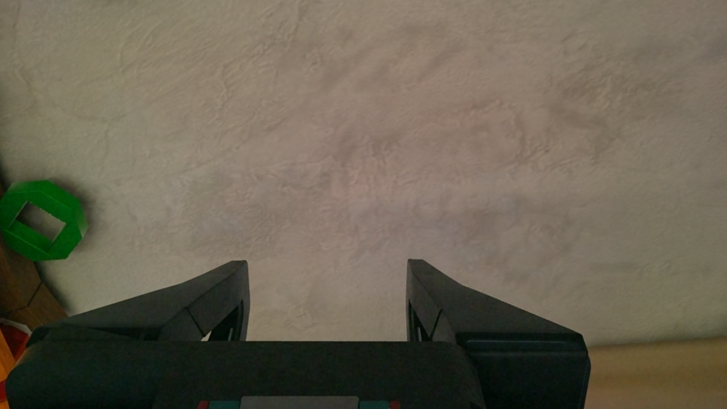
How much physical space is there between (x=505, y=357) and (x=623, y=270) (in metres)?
0.22

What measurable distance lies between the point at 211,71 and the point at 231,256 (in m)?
0.08

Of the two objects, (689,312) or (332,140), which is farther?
(689,312)

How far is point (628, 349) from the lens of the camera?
0.33 m

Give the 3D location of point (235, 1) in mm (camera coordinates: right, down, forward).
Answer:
(-44, -70, 251)

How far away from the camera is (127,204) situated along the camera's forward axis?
0.30 meters

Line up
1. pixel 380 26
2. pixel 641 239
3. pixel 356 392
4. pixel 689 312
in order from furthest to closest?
pixel 689 312
pixel 641 239
pixel 380 26
pixel 356 392

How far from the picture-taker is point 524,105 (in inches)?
10.72

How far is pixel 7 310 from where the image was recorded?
0.30 meters

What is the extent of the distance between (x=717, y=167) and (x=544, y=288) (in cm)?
8.5

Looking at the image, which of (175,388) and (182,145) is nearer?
(175,388)

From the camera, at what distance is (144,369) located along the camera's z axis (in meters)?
0.11

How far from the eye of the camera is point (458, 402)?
0.10 metres

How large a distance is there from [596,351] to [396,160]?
13.5cm

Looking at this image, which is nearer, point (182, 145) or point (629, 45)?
point (629, 45)

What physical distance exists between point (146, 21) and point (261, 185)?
0.08 m

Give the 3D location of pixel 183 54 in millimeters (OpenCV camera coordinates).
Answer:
(-64, -54, 262)

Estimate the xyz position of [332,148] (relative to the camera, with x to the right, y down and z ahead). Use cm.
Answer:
(-1.2, -2.1, 28.2)

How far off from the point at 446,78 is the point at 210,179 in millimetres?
100

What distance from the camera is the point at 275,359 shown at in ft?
0.35

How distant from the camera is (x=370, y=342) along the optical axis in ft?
0.37

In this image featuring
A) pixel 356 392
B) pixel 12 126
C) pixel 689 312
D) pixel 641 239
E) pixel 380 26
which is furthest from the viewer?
pixel 689 312

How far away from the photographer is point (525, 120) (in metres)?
0.28
